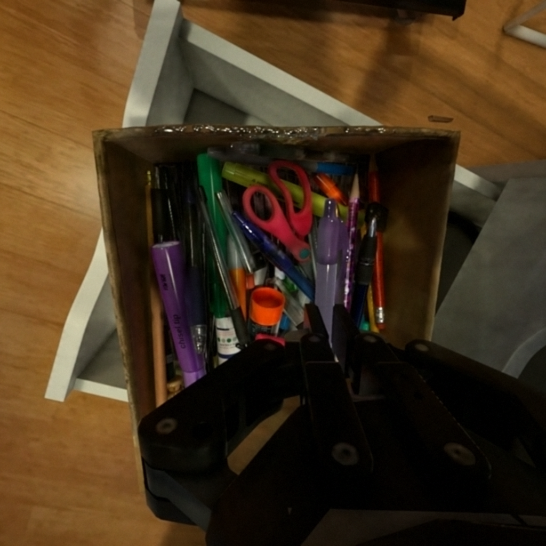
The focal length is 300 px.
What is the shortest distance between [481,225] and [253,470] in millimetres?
463

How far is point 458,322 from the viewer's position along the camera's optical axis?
0.263 metres

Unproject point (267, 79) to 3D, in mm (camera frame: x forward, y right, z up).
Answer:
(235, -4, 150)

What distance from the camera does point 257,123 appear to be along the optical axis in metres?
0.349

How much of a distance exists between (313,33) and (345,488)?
79.0 centimetres

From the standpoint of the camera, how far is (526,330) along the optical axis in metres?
0.210

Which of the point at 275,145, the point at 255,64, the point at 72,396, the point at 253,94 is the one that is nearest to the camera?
the point at 275,145

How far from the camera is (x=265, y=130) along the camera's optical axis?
159 millimetres

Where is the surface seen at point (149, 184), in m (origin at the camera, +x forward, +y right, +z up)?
(0.209, -0.085, 0.061)

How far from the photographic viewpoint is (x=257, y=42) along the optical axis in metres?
0.622

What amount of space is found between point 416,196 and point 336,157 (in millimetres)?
64

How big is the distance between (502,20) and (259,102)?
2.505ft

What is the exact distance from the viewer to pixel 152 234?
8.32 inches

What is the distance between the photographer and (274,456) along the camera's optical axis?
0.240 feet

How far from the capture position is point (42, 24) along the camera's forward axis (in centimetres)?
56.6

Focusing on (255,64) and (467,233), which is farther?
(467,233)

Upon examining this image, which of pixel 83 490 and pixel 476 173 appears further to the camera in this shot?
pixel 83 490
